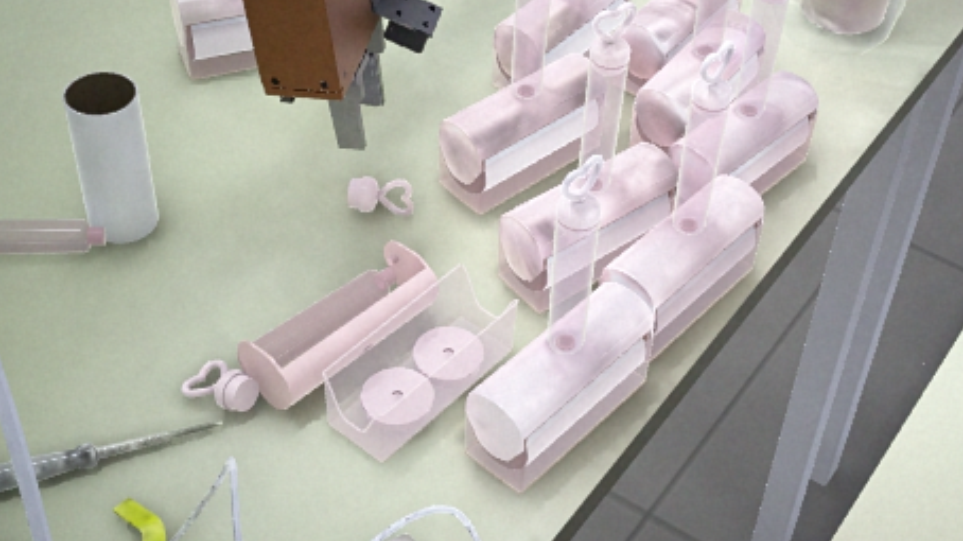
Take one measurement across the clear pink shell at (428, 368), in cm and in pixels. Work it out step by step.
Real size ≈ 6.0 cm
Opposite edges: (386, 320), (456, 400)
Apparent size = √((456 − 386)² + (400 − 320)²) = 106 px
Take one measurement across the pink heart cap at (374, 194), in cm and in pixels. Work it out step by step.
Real size ≈ 3.9 cm
Opposite edges: (348, 193), (411, 197)
Apparent size = √((411 − 348)² + (197 − 193)²) = 63 px
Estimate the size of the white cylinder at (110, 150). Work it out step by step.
Real size ≈ 10.6 cm
Opposite edges: (95, 72), (129, 241)
Apparent size = √((129 − 95)² + (241 − 72)²) = 172 px
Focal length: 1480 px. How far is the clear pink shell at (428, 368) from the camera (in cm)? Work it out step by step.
Depth = focal length × real size ÷ apparent size = 1480 × 6.0 ÷ 106 = 83.8 cm
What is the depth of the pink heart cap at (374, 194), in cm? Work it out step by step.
Depth = focal length × real size ÷ apparent size = 1480 × 3.9 ÷ 63 = 91.6 cm
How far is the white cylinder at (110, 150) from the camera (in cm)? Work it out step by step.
Depth = focal length × real size ÷ apparent size = 1480 × 10.6 ÷ 172 = 91.2 cm
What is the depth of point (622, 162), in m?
0.91
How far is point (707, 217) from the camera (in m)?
0.88
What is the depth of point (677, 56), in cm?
99.5
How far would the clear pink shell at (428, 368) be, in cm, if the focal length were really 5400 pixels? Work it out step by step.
Depth = focal length × real size ÷ apparent size = 5400 × 6.0 ÷ 106 = 305.7 cm
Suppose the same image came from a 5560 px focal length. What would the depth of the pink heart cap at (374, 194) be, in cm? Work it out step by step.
Depth = focal length × real size ÷ apparent size = 5560 × 3.9 ÷ 63 = 344.2 cm
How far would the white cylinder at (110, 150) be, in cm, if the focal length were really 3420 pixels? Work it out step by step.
Depth = focal length × real size ÷ apparent size = 3420 × 10.6 ÷ 172 = 210.8 cm
